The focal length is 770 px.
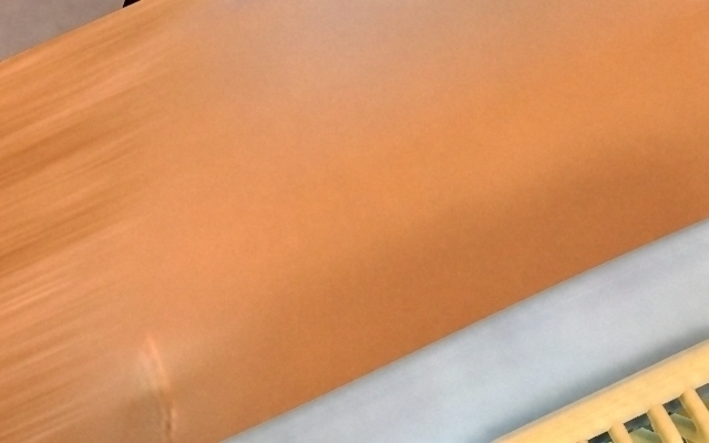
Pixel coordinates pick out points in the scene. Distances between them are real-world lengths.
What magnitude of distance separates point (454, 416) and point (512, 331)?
0.02 meters

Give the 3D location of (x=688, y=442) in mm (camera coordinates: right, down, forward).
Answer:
(85, 56, 196)

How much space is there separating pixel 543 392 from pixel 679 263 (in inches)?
1.68

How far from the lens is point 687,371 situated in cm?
15.9

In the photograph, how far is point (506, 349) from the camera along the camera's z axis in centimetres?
17.1

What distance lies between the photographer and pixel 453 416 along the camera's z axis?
169 millimetres

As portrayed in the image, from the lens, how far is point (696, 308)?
17.1 cm

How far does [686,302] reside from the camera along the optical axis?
0.561 feet

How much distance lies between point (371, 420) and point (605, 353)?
0.05m

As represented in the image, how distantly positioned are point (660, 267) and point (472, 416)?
54 millimetres

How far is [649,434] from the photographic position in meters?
0.17

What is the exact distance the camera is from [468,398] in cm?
16.9

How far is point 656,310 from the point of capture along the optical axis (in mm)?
171

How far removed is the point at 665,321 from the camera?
170mm

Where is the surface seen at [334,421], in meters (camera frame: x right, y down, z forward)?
(-0.005, 0.044, 0.170)

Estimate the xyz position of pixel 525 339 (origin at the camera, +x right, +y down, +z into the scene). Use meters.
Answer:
(0.038, 0.026, 0.171)
